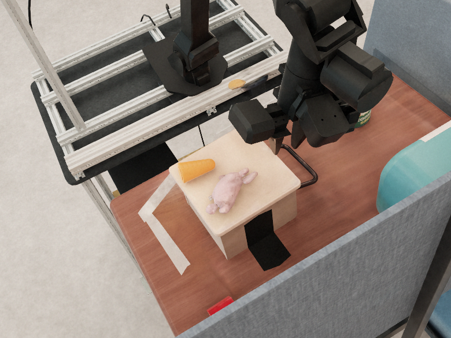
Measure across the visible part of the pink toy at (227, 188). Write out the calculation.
Actual size ≈ 8.8 cm
Opposite edges: (208, 213), (244, 167)
Apparent size = √((244 − 208)² + (213 − 167)²) = 58 px
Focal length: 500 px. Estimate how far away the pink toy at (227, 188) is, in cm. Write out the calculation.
Distance = focal length × actual size / apparent size = 500 × 8.8 / 58 = 75.9 cm
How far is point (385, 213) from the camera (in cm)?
48.4
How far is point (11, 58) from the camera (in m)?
2.39
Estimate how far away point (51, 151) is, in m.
1.97
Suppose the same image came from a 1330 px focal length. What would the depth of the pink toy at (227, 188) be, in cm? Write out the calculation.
Distance = focal length × actual size / apparent size = 1330 × 8.8 / 58 = 201.8 cm
